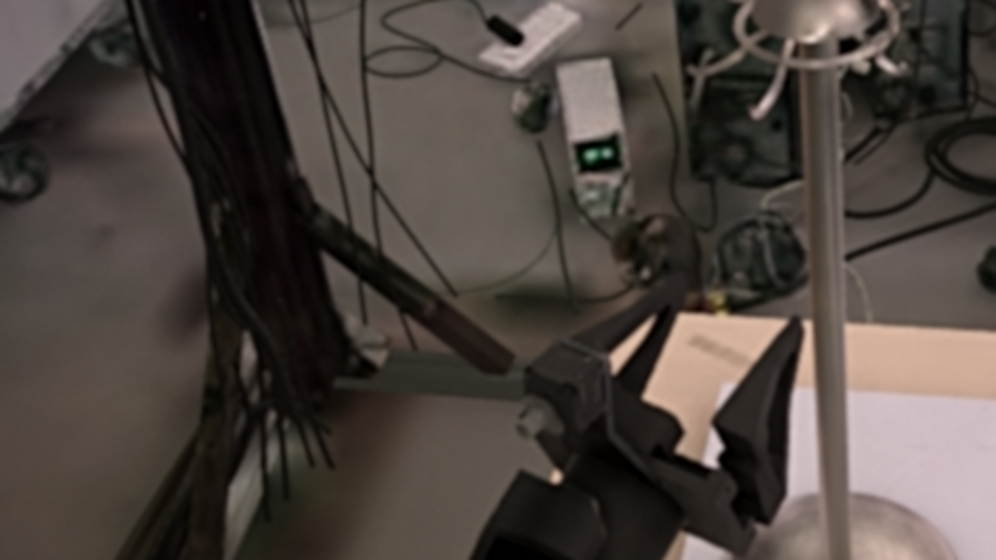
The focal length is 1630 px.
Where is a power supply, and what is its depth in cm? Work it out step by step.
Pixel: (609, 145)
Edges: (583, 61), (610, 219)
Apparent size = sqrt((610 - 583)^2 + (219 - 61)^2) = 160 px
True size ≈ 24.5 cm
Distance from the camera = focal length * true size / apparent size = 1630 * 24.5 / 160 = 249.6 cm
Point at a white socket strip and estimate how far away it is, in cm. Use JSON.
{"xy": [546, 40], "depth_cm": 272.6}
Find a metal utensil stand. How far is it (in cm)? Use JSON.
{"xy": [841, 550], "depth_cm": 94.7}
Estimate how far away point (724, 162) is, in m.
2.37
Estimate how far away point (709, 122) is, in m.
2.34
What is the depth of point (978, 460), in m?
1.05
